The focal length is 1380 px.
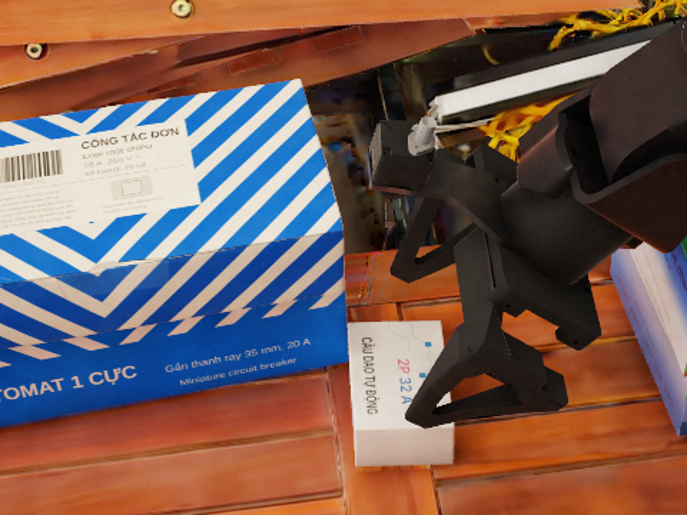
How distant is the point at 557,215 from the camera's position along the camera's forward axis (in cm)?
64.3

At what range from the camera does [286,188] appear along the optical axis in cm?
71.6

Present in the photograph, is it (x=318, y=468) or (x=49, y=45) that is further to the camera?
(x=49, y=45)

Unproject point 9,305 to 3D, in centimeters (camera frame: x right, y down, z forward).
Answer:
(-16.4, 2.4, 68.4)

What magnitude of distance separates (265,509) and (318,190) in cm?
17.4

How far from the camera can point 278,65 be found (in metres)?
0.99

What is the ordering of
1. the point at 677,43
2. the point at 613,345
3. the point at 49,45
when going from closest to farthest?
the point at 677,43 → the point at 613,345 → the point at 49,45

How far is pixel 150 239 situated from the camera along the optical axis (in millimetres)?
693

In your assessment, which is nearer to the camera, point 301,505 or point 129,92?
point 301,505

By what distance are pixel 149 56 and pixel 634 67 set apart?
42.1 cm

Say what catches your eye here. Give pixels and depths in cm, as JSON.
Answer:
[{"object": "big blue striped box", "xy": [43, 258], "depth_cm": 68.6}]

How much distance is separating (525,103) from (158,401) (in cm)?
43.6

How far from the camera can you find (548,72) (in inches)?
43.38

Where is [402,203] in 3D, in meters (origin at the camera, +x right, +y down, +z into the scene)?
(0.049, -0.044, 1.136)

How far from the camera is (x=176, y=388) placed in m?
0.79

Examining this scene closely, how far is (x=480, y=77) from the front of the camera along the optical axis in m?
1.11

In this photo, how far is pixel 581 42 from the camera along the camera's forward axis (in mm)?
1167

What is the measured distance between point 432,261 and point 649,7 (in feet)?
1.93
